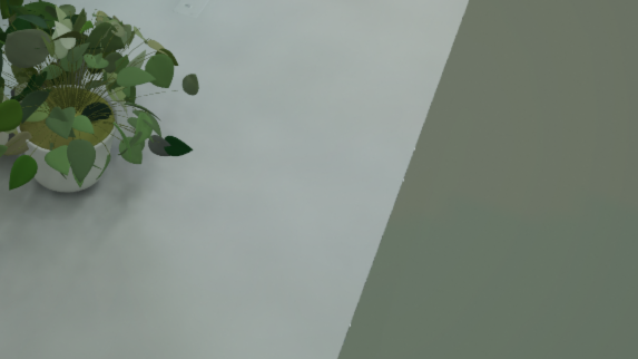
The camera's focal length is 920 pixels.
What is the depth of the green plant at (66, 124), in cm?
168.8
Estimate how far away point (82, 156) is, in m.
1.484
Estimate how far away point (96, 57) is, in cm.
165.5
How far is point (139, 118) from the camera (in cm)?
155.2
